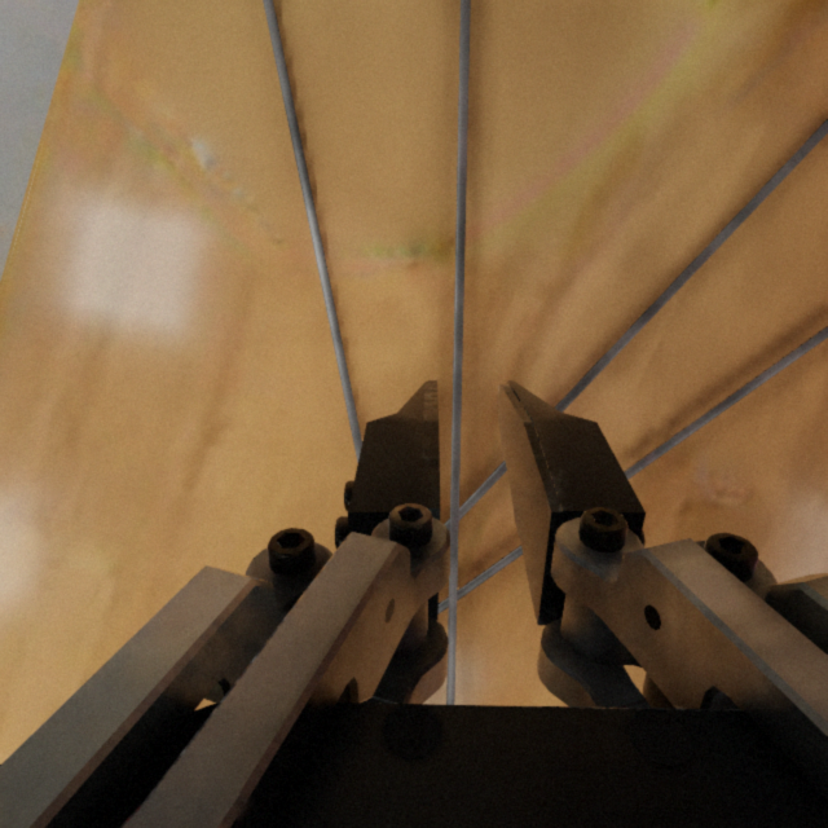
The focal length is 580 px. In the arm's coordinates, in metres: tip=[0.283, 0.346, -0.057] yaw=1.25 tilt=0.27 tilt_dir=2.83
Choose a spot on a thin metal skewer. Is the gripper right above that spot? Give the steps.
Thin metal skewer: pixel (459, 287)
Going straight down, the gripper lands at: (461, 378)
Gap right in the picture ≈ -0.002 m
Gap up in the picture ≈ 0.024 m
Picture right, in the arm's axes = (cos(yaw), sin(yaw)) = (cos(1.25), sin(1.25)) = (0.315, 0.949)
Picture up, in the arm's axes = (-sin(yaw), cos(yaw)) = (-0.949, 0.315)
Move = gap right * picture right + gap up * picture up = -0.002 * (0.315, 0.949) + 0.024 * (-0.949, 0.315) = (-0.023, 0.006) m
Goal = tip + move = (0.283, 0.346) + (-0.023, 0.006) = (0.260, 0.352) m
Distance to move = sqrt((-0.023)^2 + 0.006^2) = 0.024 m
Lined up (within 0.02 m)? 0.024 >= 0.02, so no
